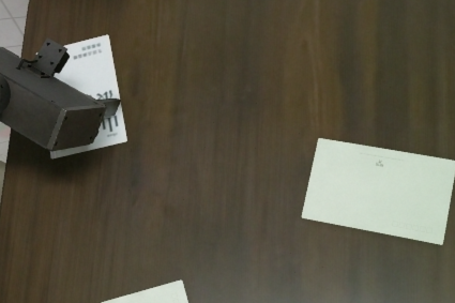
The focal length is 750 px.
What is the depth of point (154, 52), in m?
0.889
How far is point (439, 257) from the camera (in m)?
0.759
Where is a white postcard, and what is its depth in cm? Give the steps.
Pixel: (359, 173)
Edges: (310, 176), (449, 203)
Size in pixels = √((449 − 310)² + (203 − 176)²) = 142 px
Actual size ≈ 14.3 cm
Distance from the camera = focal length × actual size / size in pixels = 750 × 14.3 / 142 = 75.5 cm
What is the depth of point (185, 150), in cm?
84.7
